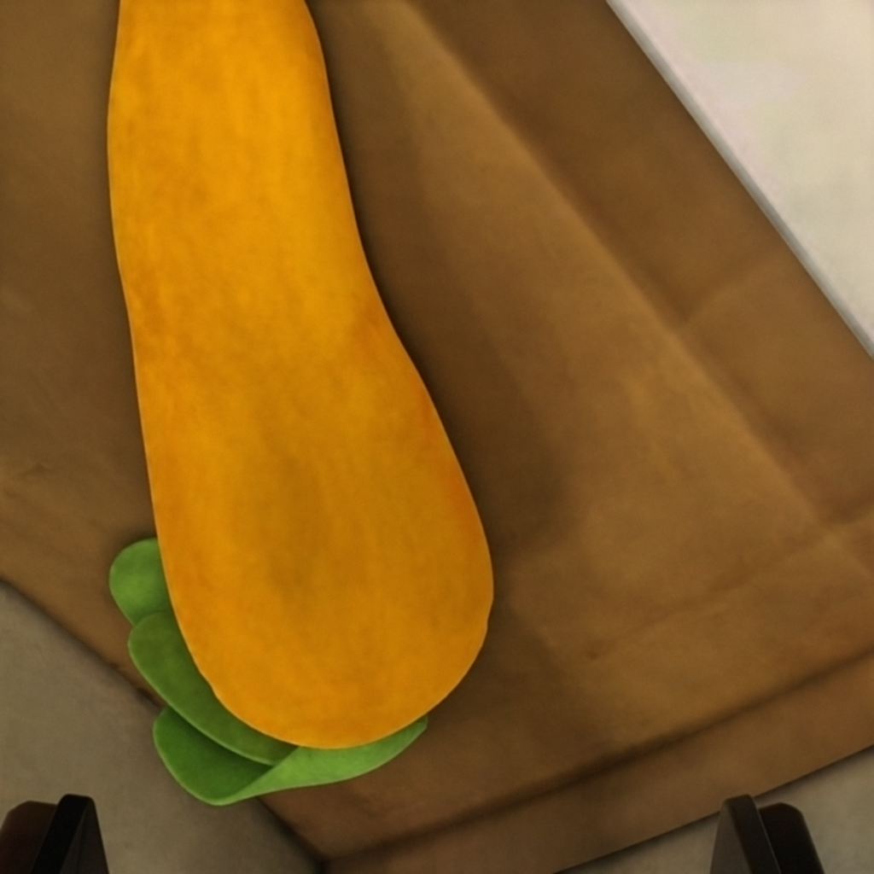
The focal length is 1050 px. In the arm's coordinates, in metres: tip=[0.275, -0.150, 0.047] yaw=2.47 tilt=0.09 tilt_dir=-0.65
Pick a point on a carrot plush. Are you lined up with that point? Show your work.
Carrot plush: at (265, 657)
Where the gripper would land: (433, 660)
Offset right in the picture: about -0.020 m
Offset up in the picture: about 0.003 m
Picture right, in the arm's axes = (cos(yaw), sin(yaw)) = (cos(2.47), sin(2.47)) = (-0.783, 0.622)
Picture up, in the arm's axes = (-sin(yaw), cos(yaw)) = (-0.622, -0.783)
Move = offset right * picture right + offset up * picture up = -0.020 * (-0.783, 0.622) + 0.003 * (-0.622, -0.783) = (0.014, -0.015) m
New position = tip + move = (0.275, -0.150) + (0.014, -0.015) = (0.289, -0.165) m
Distance to move = sqrt(0.014^2 + (-0.015)^2) = 0.021 m
Lined up (within 0.02 m)? 0.021 >= 0.02, so no
